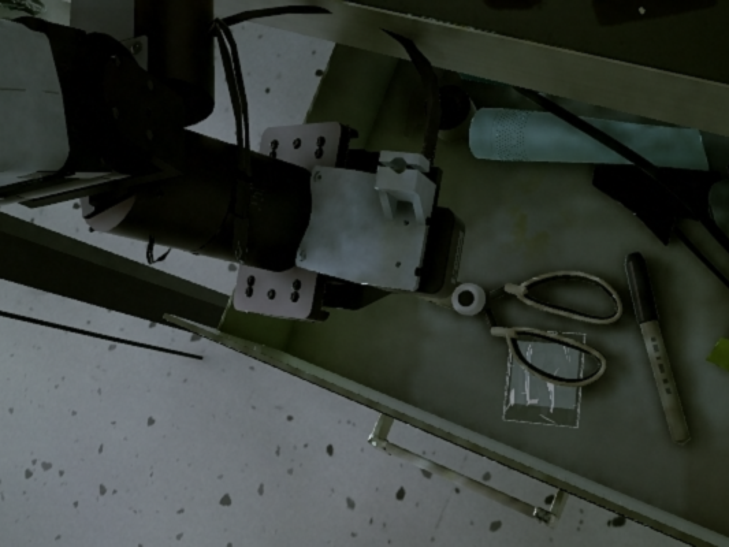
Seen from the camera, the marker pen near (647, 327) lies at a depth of 26 inches.
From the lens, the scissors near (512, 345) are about 27 inches away.
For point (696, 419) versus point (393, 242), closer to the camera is point (393, 242).
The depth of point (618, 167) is 27 inches.
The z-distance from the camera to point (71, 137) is 14 inches.
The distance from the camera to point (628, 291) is 27 inches.
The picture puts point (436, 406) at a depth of 28 inches.
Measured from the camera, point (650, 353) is 26 inches away.
